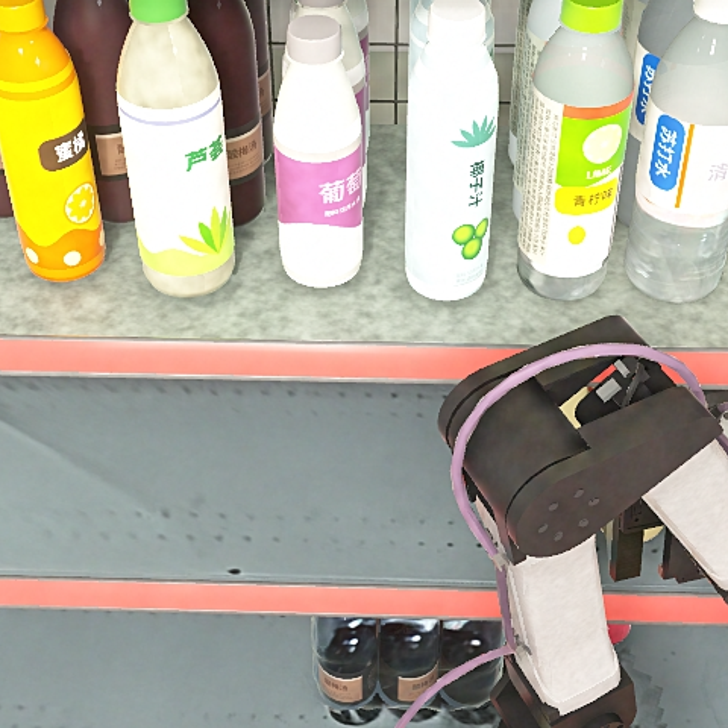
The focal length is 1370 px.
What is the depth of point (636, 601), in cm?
114.6
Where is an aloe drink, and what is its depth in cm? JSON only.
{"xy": [175, 194], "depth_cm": 93.5}
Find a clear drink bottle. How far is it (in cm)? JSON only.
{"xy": [587, 167], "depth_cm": 91.1}
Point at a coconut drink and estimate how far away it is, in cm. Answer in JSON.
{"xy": [457, 160], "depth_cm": 90.9}
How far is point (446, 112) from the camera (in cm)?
88.6
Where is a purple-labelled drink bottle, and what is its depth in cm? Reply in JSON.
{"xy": [316, 129], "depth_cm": 91.6}
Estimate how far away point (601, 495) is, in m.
0.720
